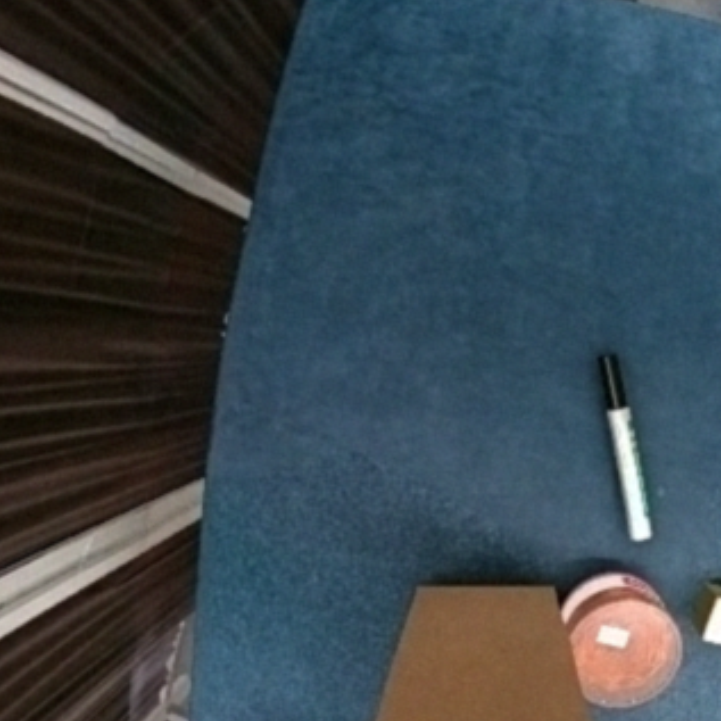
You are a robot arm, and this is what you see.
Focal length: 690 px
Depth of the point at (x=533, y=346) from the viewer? Approximately 483 mm.
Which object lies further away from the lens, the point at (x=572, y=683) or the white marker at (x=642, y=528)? Looks like the white marker at (x=642, y=528).
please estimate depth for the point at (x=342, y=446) 511 mm from the camera.
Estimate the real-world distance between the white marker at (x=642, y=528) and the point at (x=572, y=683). Straight line: 168 mm.
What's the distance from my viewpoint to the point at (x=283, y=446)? 520 mm or so.
